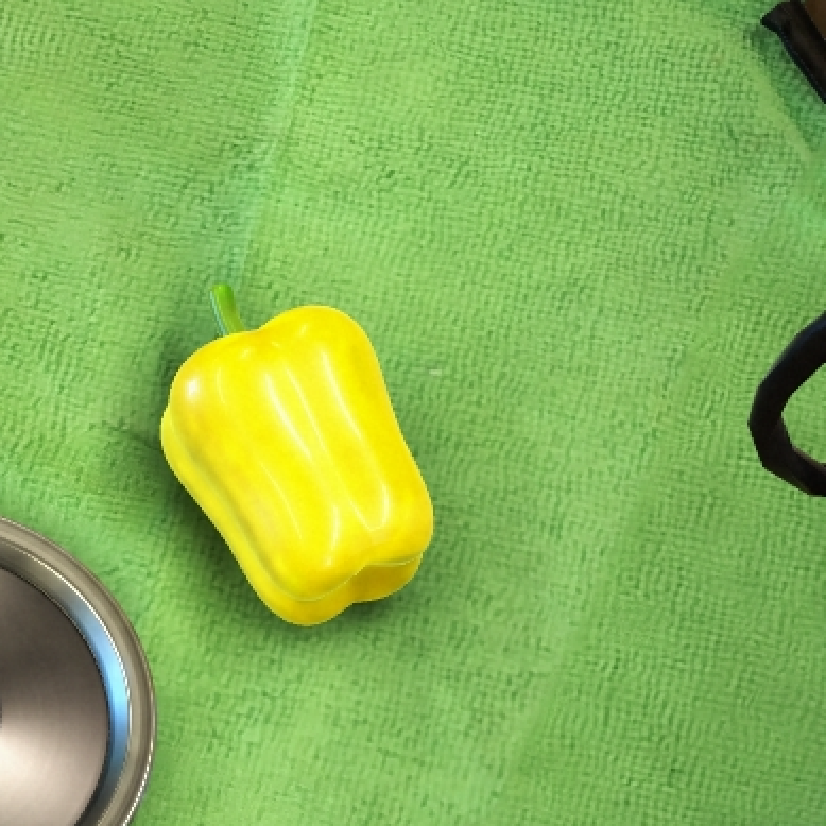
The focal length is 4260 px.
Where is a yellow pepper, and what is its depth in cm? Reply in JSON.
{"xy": [338, 455], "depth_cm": 84.9}
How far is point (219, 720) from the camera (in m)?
0.87
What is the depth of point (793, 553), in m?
0.89
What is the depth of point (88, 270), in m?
0.91
